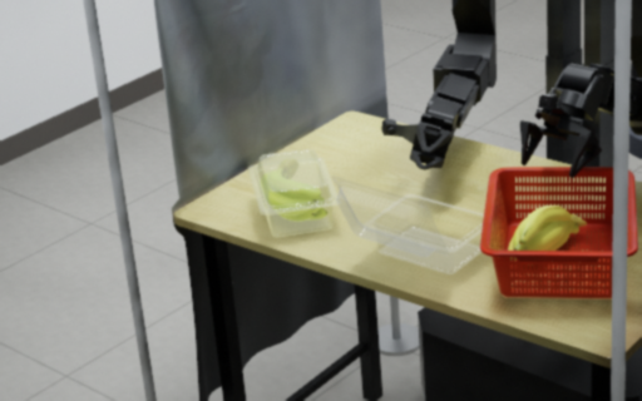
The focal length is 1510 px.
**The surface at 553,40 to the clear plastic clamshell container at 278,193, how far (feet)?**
about 2.5ft

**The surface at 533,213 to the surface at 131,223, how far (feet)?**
about 7.0ft

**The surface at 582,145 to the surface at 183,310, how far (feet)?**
about 5.7ft

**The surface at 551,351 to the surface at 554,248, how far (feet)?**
about 2.2ft

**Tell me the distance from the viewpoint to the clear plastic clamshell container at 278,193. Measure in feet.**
about 9.5ft

